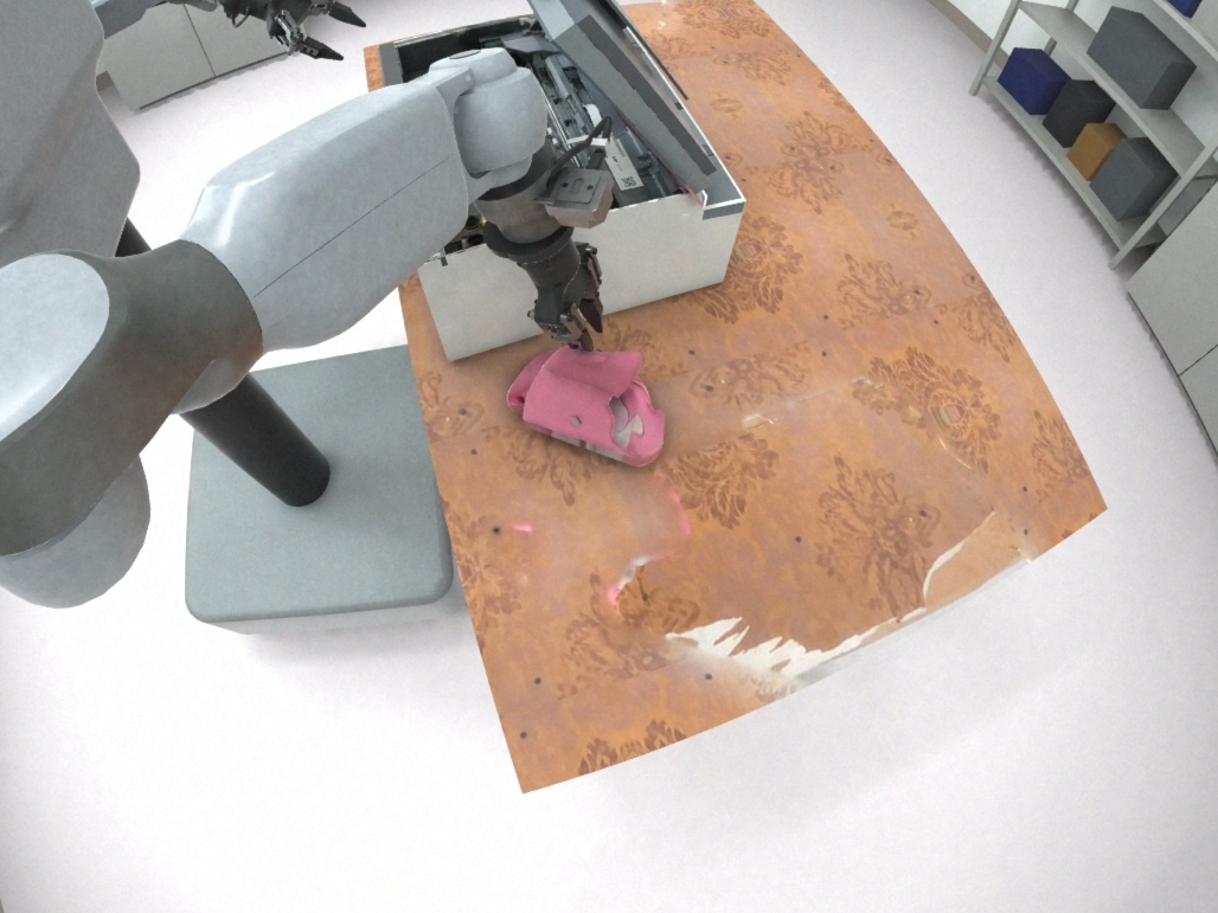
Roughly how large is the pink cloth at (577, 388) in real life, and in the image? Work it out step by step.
Real size ≈ 17.9 cm
Edges: (523, 369), (664, 419)
Size in the image = sqrt((664 - 523)^2 + (419 - 369)^2) = 150 px
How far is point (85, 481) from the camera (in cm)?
16.8
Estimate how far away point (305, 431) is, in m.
1.269
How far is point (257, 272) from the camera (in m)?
0.247
